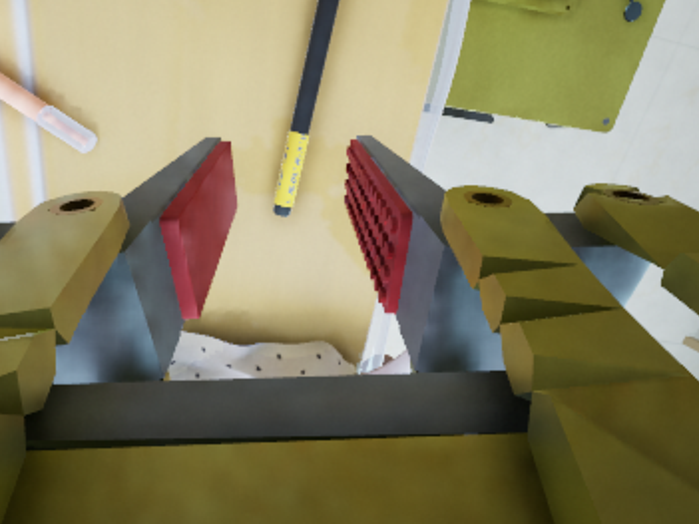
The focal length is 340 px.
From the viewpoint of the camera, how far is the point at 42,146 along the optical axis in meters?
0.142

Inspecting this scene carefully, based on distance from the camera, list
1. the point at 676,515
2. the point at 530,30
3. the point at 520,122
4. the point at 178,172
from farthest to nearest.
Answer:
the point at 520,122 → the point at 530,30 → the point at 178,172 → the point at 676,515

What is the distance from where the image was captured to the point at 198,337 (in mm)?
181

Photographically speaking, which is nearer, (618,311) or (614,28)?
(618,311)

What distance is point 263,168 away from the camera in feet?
0.545

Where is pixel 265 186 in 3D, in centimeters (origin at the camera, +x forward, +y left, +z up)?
(16.9, 4.5, 3.9)

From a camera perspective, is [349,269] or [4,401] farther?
[349,269]

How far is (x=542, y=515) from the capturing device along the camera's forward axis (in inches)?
0.81

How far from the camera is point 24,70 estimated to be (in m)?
0.131

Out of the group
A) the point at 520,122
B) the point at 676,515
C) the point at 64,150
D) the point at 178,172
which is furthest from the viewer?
the point at 520,122

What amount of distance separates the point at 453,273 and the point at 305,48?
14.8 cm

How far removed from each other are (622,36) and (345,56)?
0.727m

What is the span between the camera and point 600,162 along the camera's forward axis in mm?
1037

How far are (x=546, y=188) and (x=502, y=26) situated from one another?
55.5cm

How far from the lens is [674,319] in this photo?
1.290 m

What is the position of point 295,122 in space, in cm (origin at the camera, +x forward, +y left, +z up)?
(15.3, 2.7, 6.5)

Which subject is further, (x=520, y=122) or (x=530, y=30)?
(x=520, y=122)

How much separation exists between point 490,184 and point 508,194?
1.036 meters

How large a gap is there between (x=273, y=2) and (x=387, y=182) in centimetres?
12.8

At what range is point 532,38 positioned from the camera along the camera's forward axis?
614 mm

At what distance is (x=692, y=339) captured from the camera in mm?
1306

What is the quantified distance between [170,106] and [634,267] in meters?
0.173

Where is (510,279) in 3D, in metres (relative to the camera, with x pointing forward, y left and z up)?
(0.032, -0.013, -0.001)
